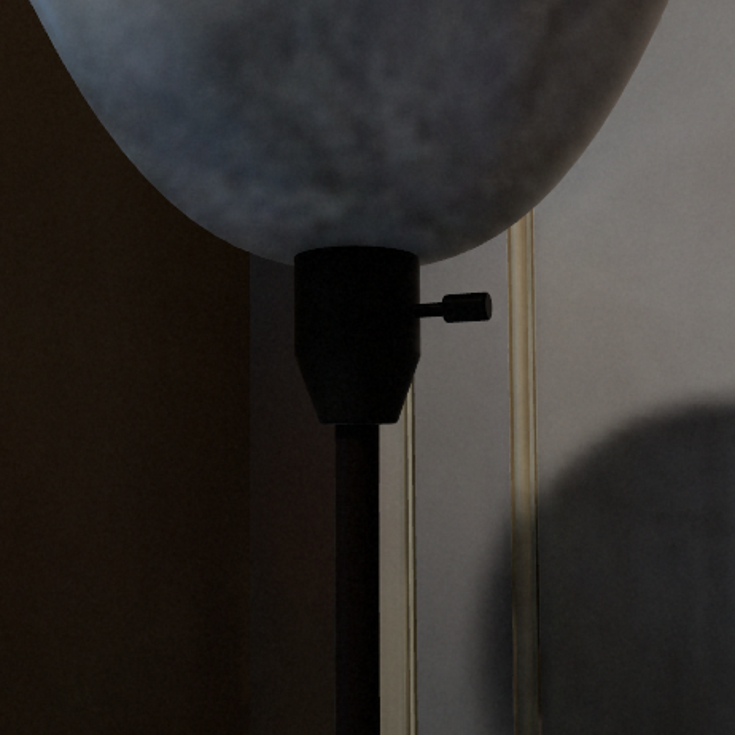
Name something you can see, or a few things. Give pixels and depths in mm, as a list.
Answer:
- floor lamp [438, 61]: 243 mm

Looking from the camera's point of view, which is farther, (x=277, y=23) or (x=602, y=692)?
(x=602, y=692)

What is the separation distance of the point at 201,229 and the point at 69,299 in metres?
0.156

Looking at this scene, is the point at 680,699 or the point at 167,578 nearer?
the point at 680,699

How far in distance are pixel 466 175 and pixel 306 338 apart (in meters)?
0.079

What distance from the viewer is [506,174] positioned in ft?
0.914

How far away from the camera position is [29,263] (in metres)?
0.770

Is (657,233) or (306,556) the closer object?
(657,233)

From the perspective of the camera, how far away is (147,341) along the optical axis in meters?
0.837

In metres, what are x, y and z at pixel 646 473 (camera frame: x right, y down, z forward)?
(0.189, 0.071, 0.570)

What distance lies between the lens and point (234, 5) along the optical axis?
0.779ft

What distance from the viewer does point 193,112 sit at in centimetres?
26.1

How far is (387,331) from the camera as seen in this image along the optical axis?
29.7cm

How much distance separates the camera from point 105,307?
812 mm

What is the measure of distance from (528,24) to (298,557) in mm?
662

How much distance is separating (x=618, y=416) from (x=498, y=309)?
12.8cm

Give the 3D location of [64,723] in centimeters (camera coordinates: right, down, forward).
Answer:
(-26.2, 30.9, 76.2)

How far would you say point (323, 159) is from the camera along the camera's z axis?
0.852 feet
